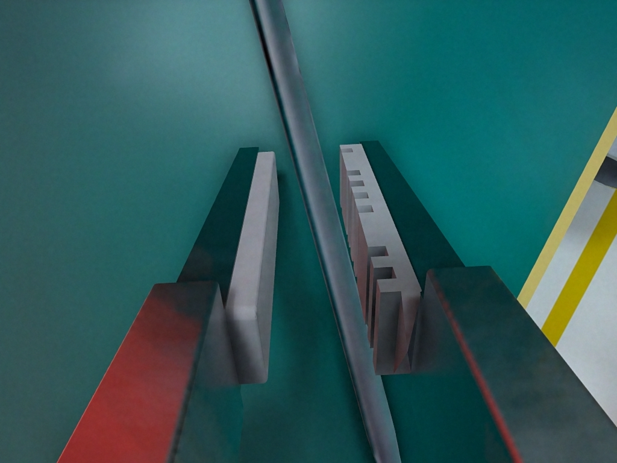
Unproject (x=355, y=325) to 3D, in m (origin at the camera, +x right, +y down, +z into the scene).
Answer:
(0.010, 0.020, 0.087)

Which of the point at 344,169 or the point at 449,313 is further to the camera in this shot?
the point at 344,169

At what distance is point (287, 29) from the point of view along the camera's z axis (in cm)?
8.1

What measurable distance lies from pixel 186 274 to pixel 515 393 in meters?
0.032

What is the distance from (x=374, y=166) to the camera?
6.7cm

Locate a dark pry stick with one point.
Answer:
(329, 233)

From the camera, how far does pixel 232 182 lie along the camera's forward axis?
0.064m

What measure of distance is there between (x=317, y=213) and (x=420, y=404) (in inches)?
1.88

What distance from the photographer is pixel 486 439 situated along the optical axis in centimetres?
2.6

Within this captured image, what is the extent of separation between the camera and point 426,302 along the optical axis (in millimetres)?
38

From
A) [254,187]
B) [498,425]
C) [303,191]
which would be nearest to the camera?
[498,425]

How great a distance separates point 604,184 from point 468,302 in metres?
0.690

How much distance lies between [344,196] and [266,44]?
0.035 m

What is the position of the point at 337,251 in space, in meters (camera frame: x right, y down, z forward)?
(0.006, 0.004, 0.085)

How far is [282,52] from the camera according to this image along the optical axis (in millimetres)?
80

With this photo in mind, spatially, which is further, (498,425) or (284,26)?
(284,26)

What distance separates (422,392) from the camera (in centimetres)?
4.1

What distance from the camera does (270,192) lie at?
0.062 meters
